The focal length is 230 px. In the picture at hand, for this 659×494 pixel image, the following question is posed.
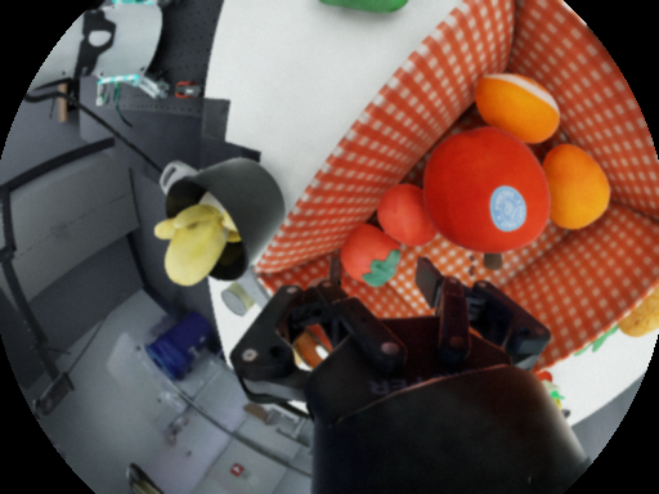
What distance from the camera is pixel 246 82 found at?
197 millimetres

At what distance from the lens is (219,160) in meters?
0.260

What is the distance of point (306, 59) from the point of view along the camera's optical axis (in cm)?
16.6

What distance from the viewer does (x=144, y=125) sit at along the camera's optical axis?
0.371m

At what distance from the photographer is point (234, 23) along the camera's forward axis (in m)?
0.162

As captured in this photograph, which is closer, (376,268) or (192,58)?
(376,268)

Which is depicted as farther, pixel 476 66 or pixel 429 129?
pixel 429 129

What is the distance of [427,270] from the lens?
143 millimetres

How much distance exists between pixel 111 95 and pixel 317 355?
83.6 cm

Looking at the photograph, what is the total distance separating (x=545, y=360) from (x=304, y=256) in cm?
19.3

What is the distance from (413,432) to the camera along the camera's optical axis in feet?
0.102

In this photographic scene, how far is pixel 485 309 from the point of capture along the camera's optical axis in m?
0.117

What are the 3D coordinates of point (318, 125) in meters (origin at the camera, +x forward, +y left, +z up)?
(0.195, 0.010, 0.111)

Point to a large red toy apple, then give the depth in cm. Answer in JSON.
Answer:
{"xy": [498, 198], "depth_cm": 9.0}

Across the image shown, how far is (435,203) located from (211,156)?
272 millimetres

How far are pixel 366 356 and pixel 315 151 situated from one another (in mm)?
186

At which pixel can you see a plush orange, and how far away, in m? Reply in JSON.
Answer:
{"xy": [518, 113], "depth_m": 0.081}

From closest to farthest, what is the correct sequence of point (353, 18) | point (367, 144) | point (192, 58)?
point (367, 144) → point (353, 18) → point (192, 58)

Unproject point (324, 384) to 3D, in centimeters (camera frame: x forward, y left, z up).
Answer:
(6.7, 0.1, -4.4)
